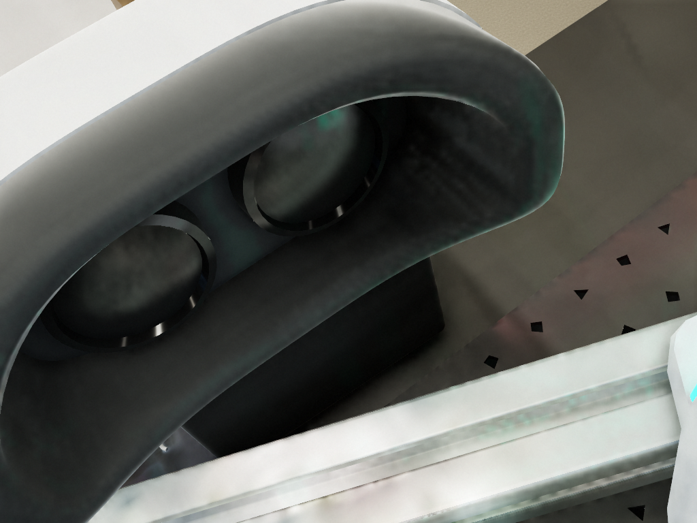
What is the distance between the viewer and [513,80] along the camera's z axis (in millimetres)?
162

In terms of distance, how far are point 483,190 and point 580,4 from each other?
1.496 m

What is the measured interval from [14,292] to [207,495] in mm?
112

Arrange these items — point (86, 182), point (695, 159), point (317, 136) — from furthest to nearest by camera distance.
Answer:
point (695, 159) → point (317, 136) → point (86, 182)

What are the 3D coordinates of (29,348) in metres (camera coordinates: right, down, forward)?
(-0.096, 0.026, 0.194)

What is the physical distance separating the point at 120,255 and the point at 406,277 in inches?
4.35

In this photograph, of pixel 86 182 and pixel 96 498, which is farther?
pixel 96 498

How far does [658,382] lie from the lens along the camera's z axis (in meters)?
0.221

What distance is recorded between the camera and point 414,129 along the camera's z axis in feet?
0.718

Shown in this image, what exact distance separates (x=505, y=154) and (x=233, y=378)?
11.0 cm

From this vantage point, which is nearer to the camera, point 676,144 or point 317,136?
point 317,136

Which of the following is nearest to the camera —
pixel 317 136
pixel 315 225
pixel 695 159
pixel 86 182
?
pixel 86 182

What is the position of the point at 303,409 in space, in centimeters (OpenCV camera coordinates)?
(-1.9, 6.3, 27.3)

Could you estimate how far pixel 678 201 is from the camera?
11.54 inches

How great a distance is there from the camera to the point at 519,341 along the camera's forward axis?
0.891ft

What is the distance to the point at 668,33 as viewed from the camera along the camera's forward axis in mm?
375

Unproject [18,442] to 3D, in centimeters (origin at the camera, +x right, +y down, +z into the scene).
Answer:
(-8.3, 4.5, 16.2)

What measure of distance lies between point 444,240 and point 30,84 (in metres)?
0.132

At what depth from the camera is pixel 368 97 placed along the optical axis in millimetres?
162

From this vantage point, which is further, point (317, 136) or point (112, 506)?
point (112, 506)

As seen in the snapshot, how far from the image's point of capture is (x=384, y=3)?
17.3cm

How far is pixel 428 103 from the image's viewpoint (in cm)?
20.3

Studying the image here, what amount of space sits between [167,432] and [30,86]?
109mm
